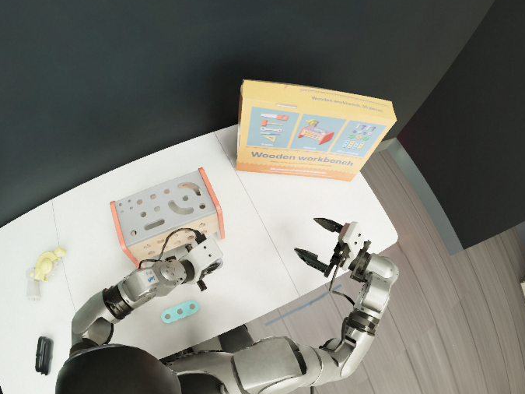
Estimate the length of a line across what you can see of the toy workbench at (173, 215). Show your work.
Physical size ≈ 24.4 cm
Endpoints: (117, 235), (218, 201)
Size in pixels = √((218 - 117)² + (235 - 201)²) = 107 px
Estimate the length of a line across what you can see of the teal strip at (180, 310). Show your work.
Physical size ≈ 10.4 cm
Endpoints: (161, 318), (198, 304)
Size in pixels = √((198 - 161)² + (318 - 304)²) = 40 px
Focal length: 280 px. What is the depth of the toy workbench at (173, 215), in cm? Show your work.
Distance = focal length × physical size / size in pixels = 280 × 24.4 / 107 = 63.9 cm
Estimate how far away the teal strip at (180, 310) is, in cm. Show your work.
Distance = focal length × physical size / size in pixels = 280 × 10.4 / 40 = 72.8 cm
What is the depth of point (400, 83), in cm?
104.5
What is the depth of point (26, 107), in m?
0.47
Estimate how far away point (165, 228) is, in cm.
60.2
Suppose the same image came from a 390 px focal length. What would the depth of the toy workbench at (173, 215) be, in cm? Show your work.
Distance = focal length × physical size / size in pixels = 390 × 24.4 / 107 = 88.9 cm
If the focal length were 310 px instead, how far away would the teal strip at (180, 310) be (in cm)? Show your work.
Distance = focal length × physical size / size in pixels = 310 × 10.4 / 40 = 80.6 cm
